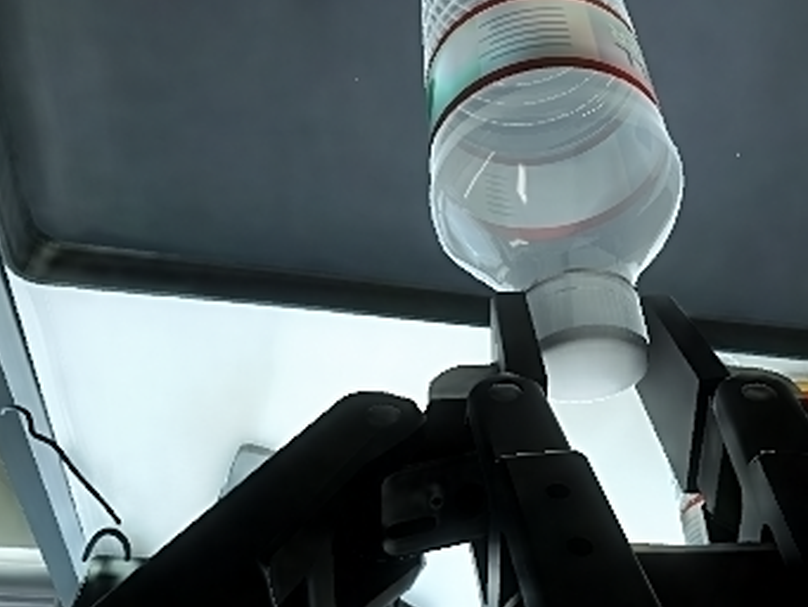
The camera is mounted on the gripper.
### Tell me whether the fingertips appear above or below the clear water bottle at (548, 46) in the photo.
Below

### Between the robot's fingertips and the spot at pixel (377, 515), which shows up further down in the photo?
The spot at pixel (377, 515)

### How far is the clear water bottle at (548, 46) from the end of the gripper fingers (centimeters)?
Roughly 6.6 cm

